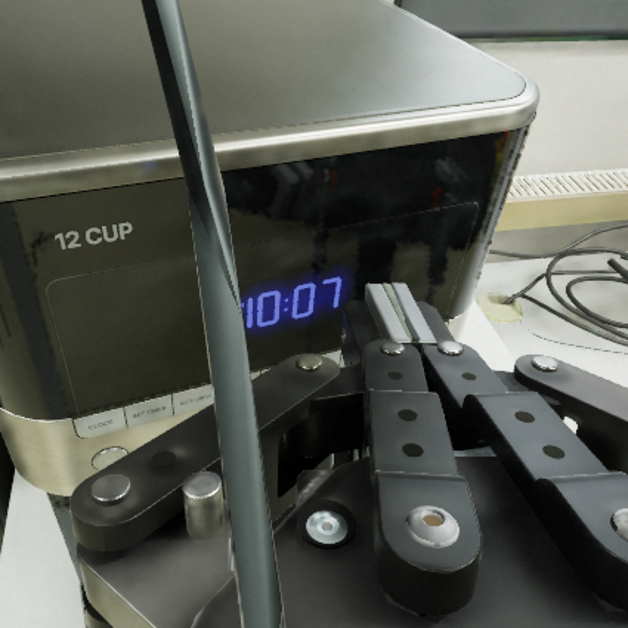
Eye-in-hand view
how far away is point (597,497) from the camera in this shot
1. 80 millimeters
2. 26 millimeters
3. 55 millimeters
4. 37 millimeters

1. 80 millimeters

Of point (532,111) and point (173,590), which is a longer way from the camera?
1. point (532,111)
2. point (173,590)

1. point (532,111)

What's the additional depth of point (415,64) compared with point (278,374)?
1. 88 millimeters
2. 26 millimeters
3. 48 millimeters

1. 88 millimeters

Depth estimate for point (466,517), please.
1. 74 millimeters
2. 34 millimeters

1. 74 millimeters

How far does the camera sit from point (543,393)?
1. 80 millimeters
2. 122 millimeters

2. 122 millimeters

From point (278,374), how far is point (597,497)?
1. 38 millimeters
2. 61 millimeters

2. 61 millimeters

